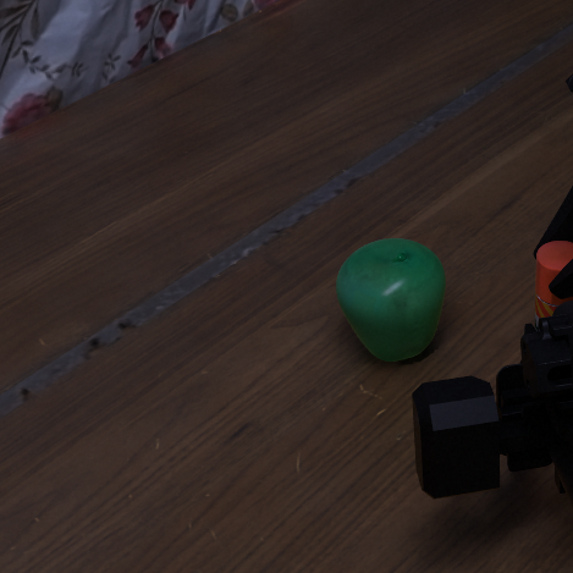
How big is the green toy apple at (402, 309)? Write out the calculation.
Physical size ≈ 7.7 cm
Opposite edges: (369, 243), (423, 350)
Size in pixels = √((423 - 369)² + (350 - 243)²) = 120 px
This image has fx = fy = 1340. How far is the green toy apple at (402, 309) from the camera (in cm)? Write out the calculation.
Depth = focal length · physical size / size in pixels = 1340 · 7.7 / 120 = 86.0 cm
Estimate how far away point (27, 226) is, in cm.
100.3
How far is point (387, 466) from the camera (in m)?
0.791
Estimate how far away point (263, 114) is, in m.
1.133
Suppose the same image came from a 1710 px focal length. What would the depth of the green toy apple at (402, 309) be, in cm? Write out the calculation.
Depth = focal length · physical size / size in pixels = 1710 · 7.7 / 120 = 109.7 cm
